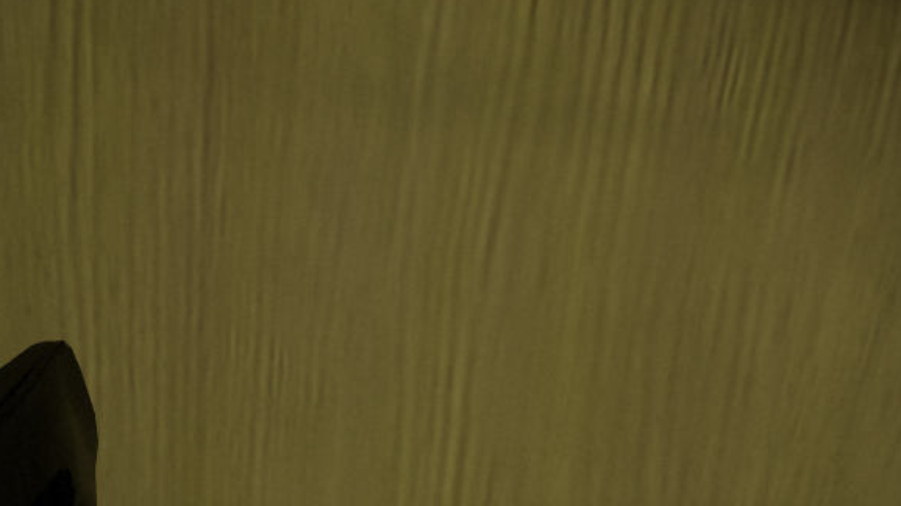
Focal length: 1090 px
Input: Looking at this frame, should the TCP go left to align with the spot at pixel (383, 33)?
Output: Yes
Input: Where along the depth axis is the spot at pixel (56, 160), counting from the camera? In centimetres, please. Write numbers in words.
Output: Thirty-one centimetres
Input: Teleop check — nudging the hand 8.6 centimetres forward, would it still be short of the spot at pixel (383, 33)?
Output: Yes
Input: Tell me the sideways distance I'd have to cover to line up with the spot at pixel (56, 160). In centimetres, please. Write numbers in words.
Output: Left: thirteen centimetres
